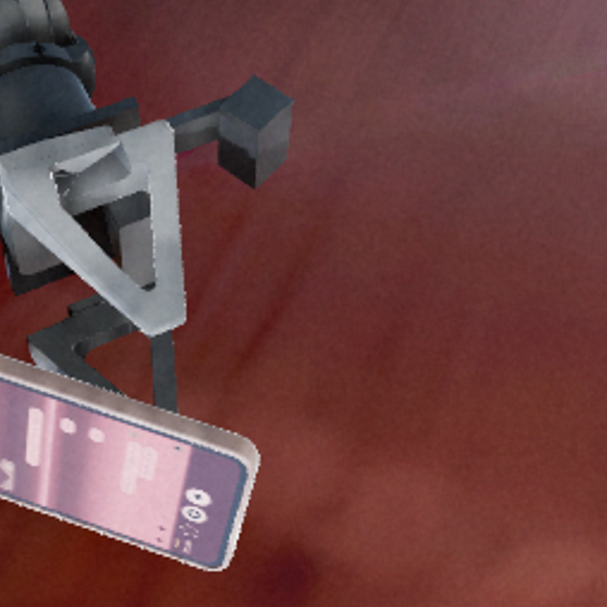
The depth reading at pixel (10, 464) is 46.4 centimeters.
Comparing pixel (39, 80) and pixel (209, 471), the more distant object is pixel (39, 80).
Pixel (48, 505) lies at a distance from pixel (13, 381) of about 7.0 centimeters.
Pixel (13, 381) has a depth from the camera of 42.8 centimeters.
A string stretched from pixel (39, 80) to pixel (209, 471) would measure 19.2 centimeters.
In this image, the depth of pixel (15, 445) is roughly 45.5 centimeters.
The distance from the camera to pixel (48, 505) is 47.6 centimeters.
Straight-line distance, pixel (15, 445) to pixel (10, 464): 1.3 centimeters.
